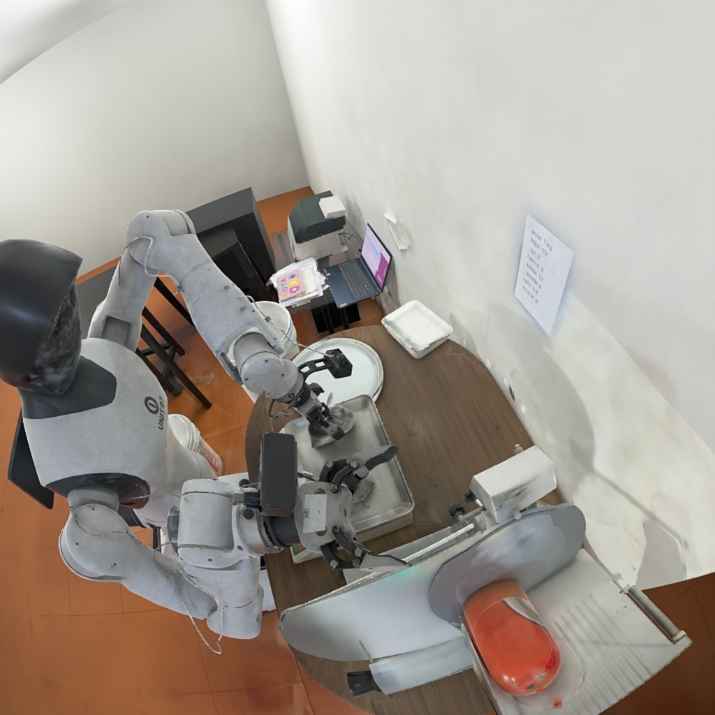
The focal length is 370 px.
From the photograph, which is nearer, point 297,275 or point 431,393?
point 431,393

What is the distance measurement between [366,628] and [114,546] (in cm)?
41.5

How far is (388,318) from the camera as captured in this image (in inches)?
47.78

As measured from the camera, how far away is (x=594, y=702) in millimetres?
270

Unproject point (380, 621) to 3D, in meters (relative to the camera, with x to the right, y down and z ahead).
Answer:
(0.037, 0.413, 0.476)

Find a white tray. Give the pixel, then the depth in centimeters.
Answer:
[423, 335], 115.3 centimeters

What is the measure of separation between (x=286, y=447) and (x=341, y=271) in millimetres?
1813

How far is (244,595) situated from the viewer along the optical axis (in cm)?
44.2

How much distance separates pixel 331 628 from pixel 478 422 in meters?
0.677

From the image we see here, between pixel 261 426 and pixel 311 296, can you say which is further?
pixel 311 296

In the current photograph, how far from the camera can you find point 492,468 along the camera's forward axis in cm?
48.4

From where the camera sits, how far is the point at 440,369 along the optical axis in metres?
1.104

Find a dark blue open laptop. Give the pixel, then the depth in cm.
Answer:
(356, 287), 192.1 cm

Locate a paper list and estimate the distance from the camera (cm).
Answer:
(541, 268), 66.2 cm

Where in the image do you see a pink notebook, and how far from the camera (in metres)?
(285, 282), 1.955 metres

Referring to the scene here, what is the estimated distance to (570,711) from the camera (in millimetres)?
279

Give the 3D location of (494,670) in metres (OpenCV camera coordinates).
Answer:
(0.191, 0.437, 0.359)

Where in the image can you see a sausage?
[501, 607]

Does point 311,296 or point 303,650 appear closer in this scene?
point 303,650

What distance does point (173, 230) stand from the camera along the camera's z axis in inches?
23.19

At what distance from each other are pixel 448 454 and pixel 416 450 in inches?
3.43

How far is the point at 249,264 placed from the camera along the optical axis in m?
2.096
